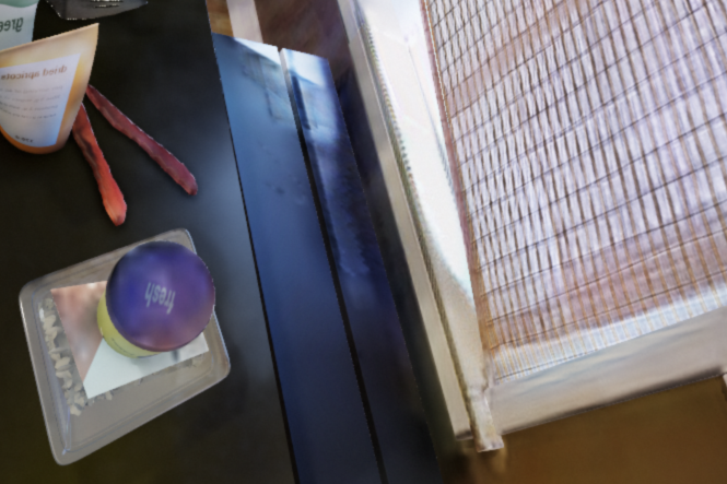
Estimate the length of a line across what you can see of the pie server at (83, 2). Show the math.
Actual size ~ 11.7 cm
Endpoints: (47, 2), (147, 2)
Size in pixels = 147 - 47 = 100 px
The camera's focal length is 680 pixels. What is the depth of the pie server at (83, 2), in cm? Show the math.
Depth = focal length * actual size / size in pixels = 680 * 11.7 / 100 = 79.6 cm
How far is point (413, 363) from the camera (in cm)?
135.9
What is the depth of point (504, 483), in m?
1.158
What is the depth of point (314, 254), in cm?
125.8
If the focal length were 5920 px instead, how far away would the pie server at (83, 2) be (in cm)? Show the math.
Depth = focal length * actual size / size in pixels = 5920 * 11.7 / 100 = 692.6 cm
